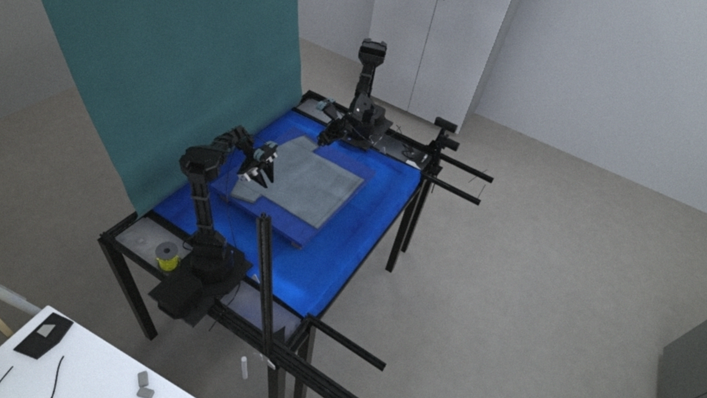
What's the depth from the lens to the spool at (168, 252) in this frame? approx. 1.37 meters
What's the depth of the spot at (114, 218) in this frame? approx. 2.39 meters
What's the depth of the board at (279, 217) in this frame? approx. 1.51 meters
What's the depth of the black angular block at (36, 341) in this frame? approx. 1.20 meters
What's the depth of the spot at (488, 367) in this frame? approx. 2.08 meters
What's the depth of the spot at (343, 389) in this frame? approx. 1.18 meters
